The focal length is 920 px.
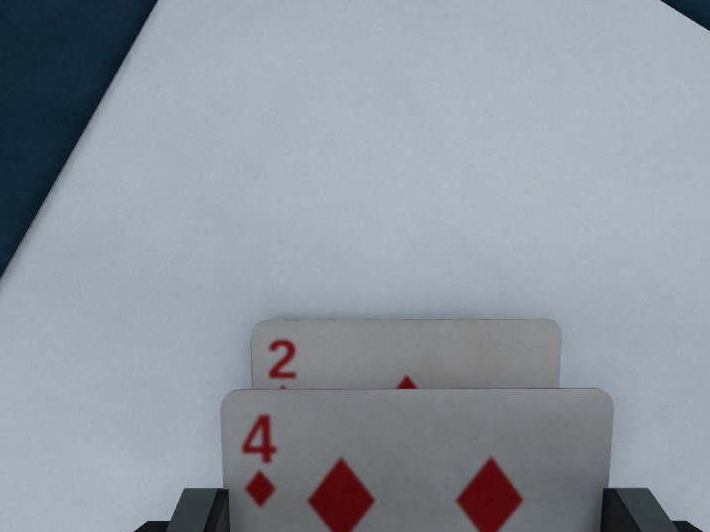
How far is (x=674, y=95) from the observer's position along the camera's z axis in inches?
6.31

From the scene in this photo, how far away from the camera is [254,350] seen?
168mm

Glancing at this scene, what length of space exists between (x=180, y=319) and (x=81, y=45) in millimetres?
52

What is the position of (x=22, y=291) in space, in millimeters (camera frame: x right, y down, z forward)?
(-62, 5, 171)

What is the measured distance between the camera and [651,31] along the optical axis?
0.521 feet

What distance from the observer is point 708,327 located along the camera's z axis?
0.549ft

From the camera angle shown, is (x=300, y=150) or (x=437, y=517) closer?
(x=437, y=517)

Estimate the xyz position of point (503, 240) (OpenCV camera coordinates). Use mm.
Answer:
(27, -5, 166)

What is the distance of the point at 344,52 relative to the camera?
160mm

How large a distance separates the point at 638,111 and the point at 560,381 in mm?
51

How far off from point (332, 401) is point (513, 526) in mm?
34

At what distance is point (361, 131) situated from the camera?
16.3 cm

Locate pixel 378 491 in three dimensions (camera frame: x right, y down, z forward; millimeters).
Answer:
(4, 33, 134)

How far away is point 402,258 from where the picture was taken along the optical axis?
16.7 cm

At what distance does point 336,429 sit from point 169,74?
71 mm

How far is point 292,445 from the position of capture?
0.132 meters

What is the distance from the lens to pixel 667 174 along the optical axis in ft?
0.534

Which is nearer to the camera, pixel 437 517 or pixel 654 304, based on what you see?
pixel 437 517

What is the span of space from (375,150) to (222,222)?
0.031 metres

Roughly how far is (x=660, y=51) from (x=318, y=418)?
0.286ft

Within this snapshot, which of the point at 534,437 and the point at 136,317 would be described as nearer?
the point at 534,437
